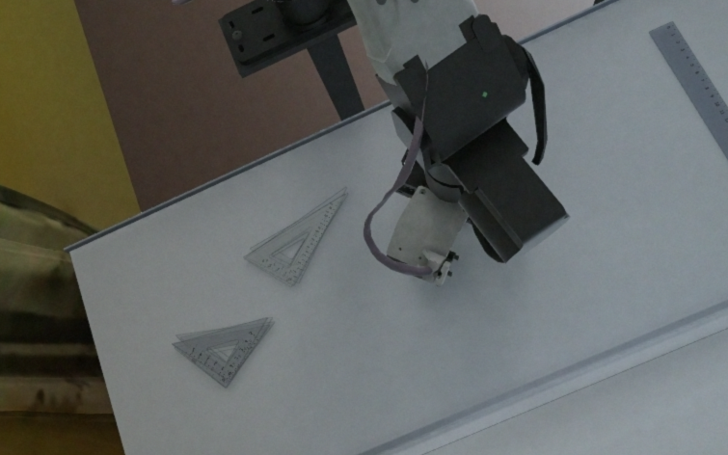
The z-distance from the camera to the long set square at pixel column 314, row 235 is 0.644m.
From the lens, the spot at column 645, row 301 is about 0.582m away.
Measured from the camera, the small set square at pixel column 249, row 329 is 0.630m away.
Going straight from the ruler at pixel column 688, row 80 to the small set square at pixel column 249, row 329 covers 0.538m.
